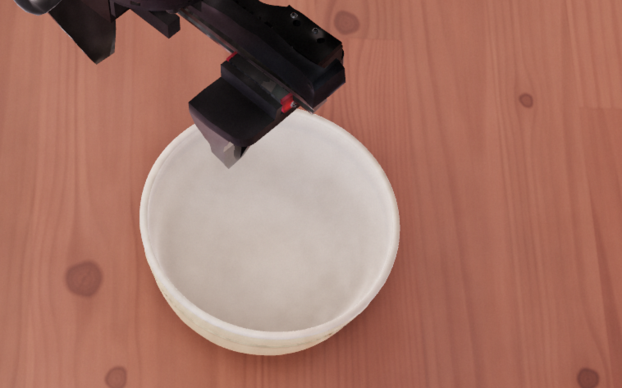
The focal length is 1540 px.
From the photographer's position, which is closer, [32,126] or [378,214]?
[378,214]

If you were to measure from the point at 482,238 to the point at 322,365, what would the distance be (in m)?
0.107

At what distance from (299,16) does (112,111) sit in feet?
0.684

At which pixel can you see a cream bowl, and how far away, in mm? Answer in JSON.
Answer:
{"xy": [304, 184], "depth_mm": 742}

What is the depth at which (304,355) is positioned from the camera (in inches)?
28.49

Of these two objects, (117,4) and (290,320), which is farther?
(290,320)

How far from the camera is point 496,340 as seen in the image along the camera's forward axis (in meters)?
0.740

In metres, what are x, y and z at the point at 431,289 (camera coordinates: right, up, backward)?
(0.058, -0.047, -0.748)

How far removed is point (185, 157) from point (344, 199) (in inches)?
3.10

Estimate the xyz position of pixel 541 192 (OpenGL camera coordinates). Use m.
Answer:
(0.117, 0.001, -0.780)

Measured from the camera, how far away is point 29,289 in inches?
28.41

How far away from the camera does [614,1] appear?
2.759ft

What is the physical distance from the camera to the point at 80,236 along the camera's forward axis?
738mm

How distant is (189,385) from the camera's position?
71.0 cm

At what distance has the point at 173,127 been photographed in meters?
0.771

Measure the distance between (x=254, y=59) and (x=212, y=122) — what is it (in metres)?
0.029

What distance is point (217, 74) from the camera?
0.789 metres

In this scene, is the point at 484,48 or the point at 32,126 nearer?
the point at 32,126
